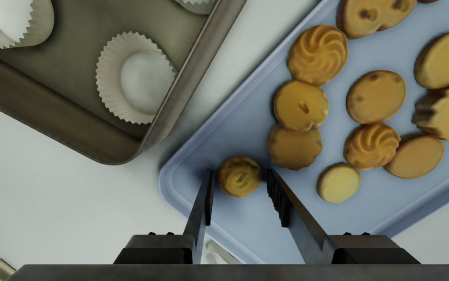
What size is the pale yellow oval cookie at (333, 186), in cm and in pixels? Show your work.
Real span ≈ 4.2 cm
Endpoints: (322, 198), (354, 166)
Span in the image = sqrt((354 - 322)^2 + (198 - 166)^2) = 45 px
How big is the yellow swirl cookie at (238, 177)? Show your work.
Real span ≈ 4.0 cm
Endpoints: (218, 177), (261, 177)
Span in the image = 261 - 218 = 43 px
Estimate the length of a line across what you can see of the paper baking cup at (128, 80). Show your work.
Real span ≈ 5.8 cm
Endpoints: (112, 112), (151, 39)
Span in the image = sqrt((151 - 112)^2 + (112 - 39)^2) = 83 px
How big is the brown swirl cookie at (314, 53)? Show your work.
Real span ≈ 4.2 cm
Endpoints: (290, 47), (346, 61)
Span in the image = sqrt((346 - 290)^2 + (61 - 47)^2) = 58 px
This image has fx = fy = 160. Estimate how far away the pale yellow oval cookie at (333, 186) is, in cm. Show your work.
Distance from the camera = focal length * real span / span in the image = 160 * 4.2 / 45 = 14.9 cm
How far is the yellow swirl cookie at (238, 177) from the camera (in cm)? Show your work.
Distance from the camera = focal length * real span / span in the image = 160 * 4.0 / 43 = 14.9 cm
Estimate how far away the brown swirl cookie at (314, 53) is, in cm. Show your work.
Distance from the camera = focal length * real span / span in the image = 160 * 4.2 / 58 = 11.6 cm
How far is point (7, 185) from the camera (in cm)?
16.4
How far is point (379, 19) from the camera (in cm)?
11.1
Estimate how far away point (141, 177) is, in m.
0.161
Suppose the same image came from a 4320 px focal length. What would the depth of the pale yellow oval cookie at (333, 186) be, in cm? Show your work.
Distance from the camera = focal length * real span / span in the image = 4320 * 4.2 / 45 = 403.2 cm
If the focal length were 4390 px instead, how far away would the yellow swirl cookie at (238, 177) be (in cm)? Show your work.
Distance from the camera = focal length * real span / span in the image = 4390 * 4.0 / 43 = 408.4 cm
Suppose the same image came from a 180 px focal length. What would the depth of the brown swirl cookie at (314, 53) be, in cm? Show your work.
Distance from the camera = focal length * real span / span in the image = 180 * 4.2 / 58 = 13.0 cm
